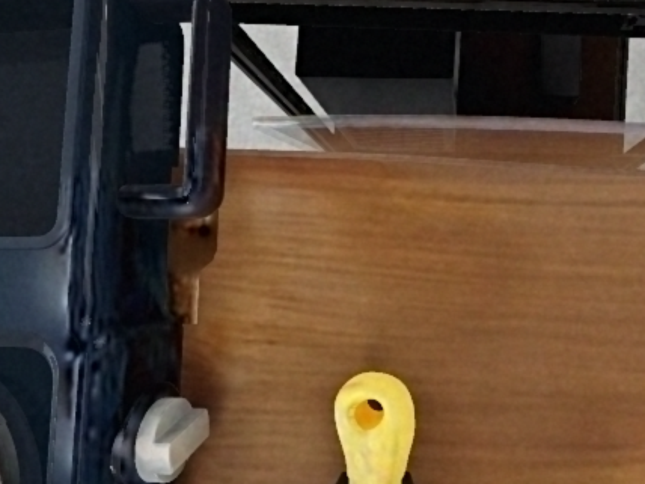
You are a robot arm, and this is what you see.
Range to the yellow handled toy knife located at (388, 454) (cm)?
I'd estimate 15.5 cm.
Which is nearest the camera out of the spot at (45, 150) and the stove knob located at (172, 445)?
the stove knob located at (172, 445)
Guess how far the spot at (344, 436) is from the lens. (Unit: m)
Estimated at 0.161 m.
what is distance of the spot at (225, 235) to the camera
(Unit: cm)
The spot at (225, 235) sits about 20.7 cm away.
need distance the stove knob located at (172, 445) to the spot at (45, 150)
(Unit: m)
Best guess: 0.126 m.
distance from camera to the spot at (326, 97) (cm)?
Approximately 55.9 cm.
